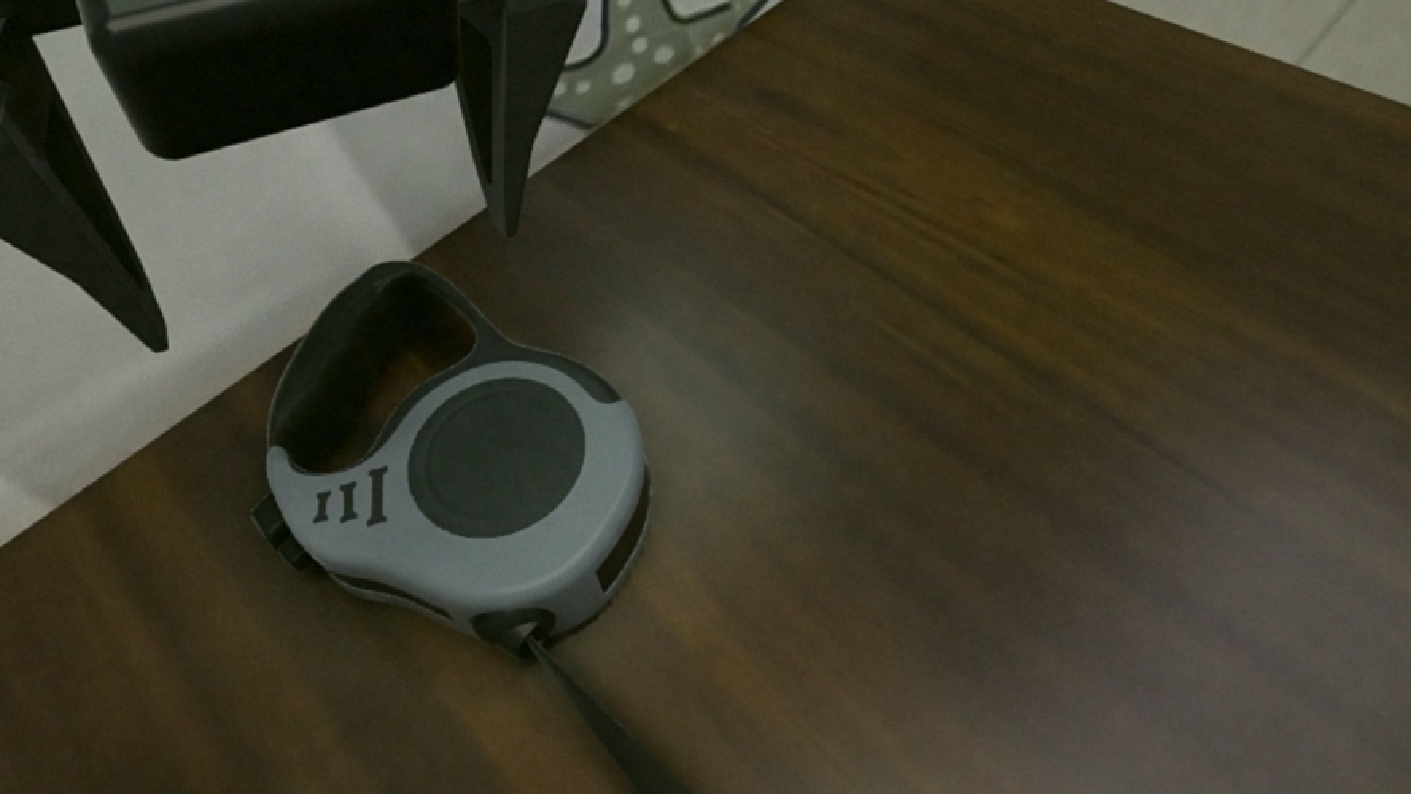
[request] Would a 4 cm slot accommodate the grey retractable leash located at (505, 467) widthwise? Reply YES or NO.
[reply] NO.
[request] From this vantage point, how far off is the grey retractable leash located at (505, 467) in centimeters?
[reply] 27.9
